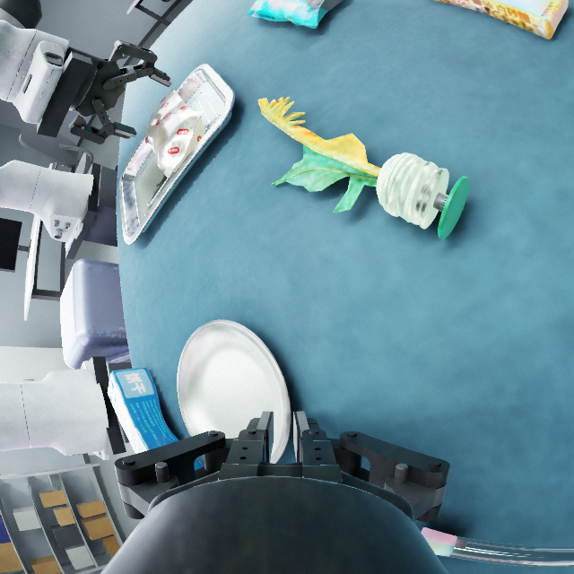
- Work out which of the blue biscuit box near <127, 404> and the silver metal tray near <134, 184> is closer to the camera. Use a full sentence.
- Depth-wise, of the blue biscuit box near <127, 404> and the silver metal tray near <134, 184>, the nearer is the blue biscuit box.
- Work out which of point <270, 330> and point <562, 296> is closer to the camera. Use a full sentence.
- Depth-wise, of point <270, 330> and point <562, 296>, the nearer is point <562, 296>.
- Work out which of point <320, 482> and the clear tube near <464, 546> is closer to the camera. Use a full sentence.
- Depth-wise, of point <320, 482> and the clear tube near <464, 546>, the nearer is point <320, 482>.
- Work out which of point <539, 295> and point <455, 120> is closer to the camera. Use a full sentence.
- Depth-wise, of point <539, 295> and point <455, 120>, the nearer is point <539, 295>.
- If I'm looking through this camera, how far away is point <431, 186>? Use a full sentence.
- Looking through the camera, point <431, 186> is about 12.5 cm away.
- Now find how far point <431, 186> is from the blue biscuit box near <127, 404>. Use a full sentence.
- As the crow flies, the blue biscuit box near <127, 404> to point <431, 186> is 33.3 cm.
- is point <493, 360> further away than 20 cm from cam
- no
